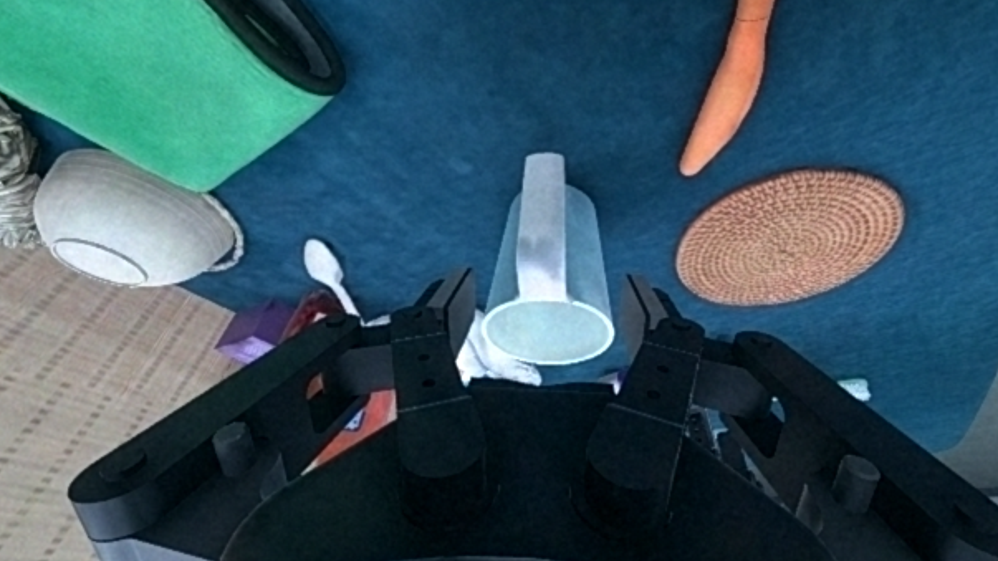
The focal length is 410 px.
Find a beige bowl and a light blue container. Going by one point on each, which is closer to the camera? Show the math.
Beige bowl: at (90, 187), depth ~ 27.0 cm
Light blue container: at (558, 267), depth ~ 19.5 cm
Depths: 19.5 < 27.0
Answer: light blue container
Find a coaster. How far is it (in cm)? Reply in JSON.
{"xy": [841, 224], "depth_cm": 29.3}
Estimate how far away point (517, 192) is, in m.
0.295
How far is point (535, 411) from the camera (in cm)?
7.7
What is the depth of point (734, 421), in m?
0.103
